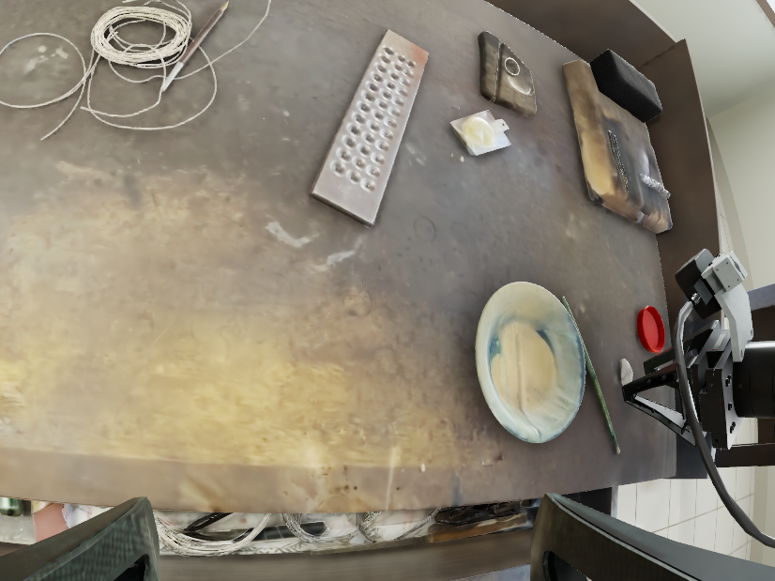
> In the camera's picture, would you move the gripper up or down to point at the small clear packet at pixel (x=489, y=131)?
Up
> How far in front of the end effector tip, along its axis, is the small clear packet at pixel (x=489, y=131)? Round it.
About 36 cm
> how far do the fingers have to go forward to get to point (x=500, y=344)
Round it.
About 26 cm
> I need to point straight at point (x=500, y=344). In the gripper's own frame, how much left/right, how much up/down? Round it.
13 cm to the right, 5 cm down
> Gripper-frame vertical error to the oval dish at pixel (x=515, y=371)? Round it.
7 cm down
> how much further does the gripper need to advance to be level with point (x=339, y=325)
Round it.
About 23 cm
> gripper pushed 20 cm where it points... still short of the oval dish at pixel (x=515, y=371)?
Yes
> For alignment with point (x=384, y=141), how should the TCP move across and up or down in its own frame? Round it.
4 cm to the right, 9 cm up
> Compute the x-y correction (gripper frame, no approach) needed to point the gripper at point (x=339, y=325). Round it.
1 cm to the right, 3 cm down
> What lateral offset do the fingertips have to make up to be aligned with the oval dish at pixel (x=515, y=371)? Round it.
14 cm to the right
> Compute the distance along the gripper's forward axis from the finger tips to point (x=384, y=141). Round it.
About 30 cm
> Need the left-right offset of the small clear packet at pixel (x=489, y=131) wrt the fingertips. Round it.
14 cm to the right
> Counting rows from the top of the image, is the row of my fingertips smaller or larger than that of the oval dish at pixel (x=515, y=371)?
Larger
